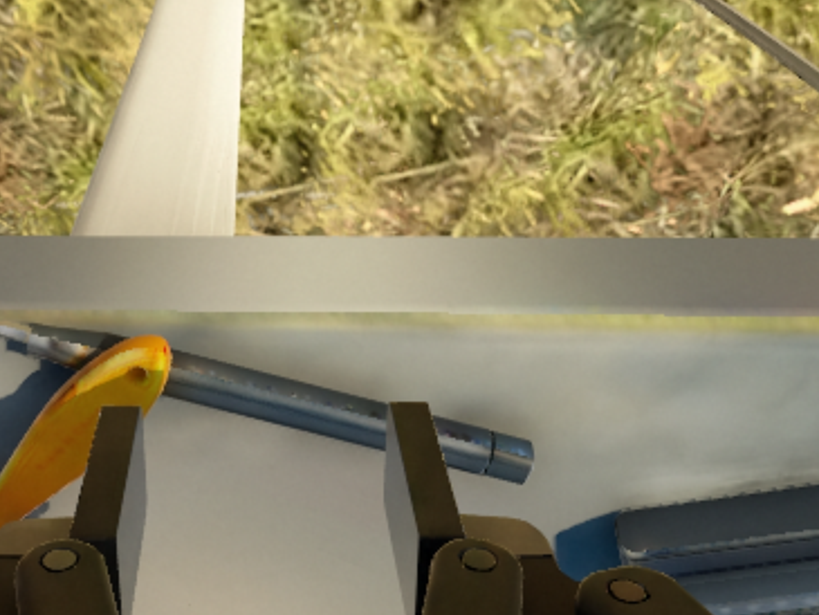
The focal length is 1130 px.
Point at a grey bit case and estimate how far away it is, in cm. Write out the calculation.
Pixel: (694, 530)
Edge pixels: (753, 493), (757, 567)
Span in the image = √((757 - 753)² + (567 - 493)²) = 74 px
Actual span ≈ 1.8 cm
Distance from the camera = focal length × actual span / span in the image = 1130 × 1.8 / 74 = 27.5 cm
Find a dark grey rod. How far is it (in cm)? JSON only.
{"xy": [283, 407], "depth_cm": 28.0}
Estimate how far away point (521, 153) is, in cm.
102.4
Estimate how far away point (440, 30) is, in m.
0.972
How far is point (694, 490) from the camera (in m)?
0.297
